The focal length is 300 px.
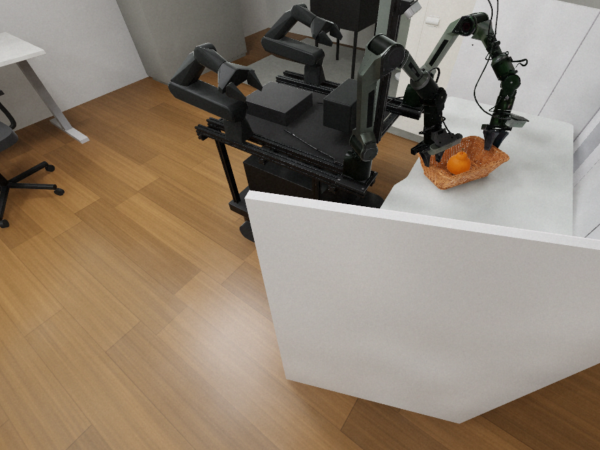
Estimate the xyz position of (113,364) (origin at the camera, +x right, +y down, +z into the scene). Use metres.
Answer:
(-0.878, 0.661, 1.488)

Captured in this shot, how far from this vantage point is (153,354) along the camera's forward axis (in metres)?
1.507

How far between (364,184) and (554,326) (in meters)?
0.639

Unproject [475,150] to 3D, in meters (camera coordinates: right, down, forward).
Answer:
(0.715, -0.304, 1.174)

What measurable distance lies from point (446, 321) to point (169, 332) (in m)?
1.389

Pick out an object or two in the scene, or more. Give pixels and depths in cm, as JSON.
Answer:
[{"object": "orange produce", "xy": [455, 161], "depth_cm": 109.6}]

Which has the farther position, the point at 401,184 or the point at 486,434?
the point at 486,434

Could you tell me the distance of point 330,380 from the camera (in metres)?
1.232

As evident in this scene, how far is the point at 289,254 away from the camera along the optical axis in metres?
0.604

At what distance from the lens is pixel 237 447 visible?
124.3cm

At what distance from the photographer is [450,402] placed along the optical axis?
1057 millimetres

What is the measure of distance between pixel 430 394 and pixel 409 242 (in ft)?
2.748

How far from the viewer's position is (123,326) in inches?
63.39

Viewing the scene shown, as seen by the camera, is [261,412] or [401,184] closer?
[401,184]

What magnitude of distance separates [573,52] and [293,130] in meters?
1.302

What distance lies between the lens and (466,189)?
3.592ft

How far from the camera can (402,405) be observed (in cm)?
124.0
